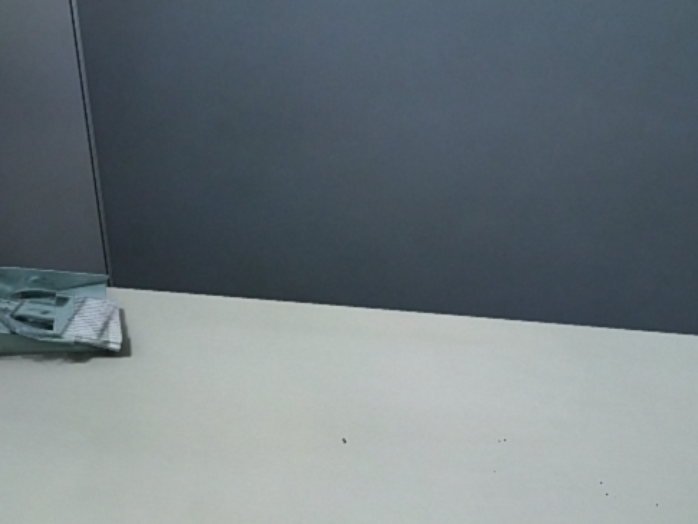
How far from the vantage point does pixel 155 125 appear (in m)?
0.996

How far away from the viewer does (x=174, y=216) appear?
3.434 feet

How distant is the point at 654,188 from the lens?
96.1cm

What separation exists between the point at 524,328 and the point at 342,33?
0.428 metres

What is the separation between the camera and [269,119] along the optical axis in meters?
0.976

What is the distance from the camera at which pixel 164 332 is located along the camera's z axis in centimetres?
63.7

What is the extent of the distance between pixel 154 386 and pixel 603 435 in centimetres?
31.3

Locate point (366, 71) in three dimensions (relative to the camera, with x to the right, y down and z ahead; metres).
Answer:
(0.021, -0.222, 0.937)

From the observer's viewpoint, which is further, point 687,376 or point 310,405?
point 687,376

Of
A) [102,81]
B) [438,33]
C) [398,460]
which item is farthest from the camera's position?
[102,81]

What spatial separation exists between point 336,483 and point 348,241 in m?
0.577

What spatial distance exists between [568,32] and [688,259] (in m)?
0.322

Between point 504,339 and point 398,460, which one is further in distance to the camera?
point 504,339

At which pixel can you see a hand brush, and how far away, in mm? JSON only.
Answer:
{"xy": [85, 323], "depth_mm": 602}

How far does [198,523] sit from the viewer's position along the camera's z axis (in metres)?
0.440

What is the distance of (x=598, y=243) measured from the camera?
3.274 feet

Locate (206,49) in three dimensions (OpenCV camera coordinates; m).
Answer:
(-0.169, -0.251, 0.948)

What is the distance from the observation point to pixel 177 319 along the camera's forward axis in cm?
65.8
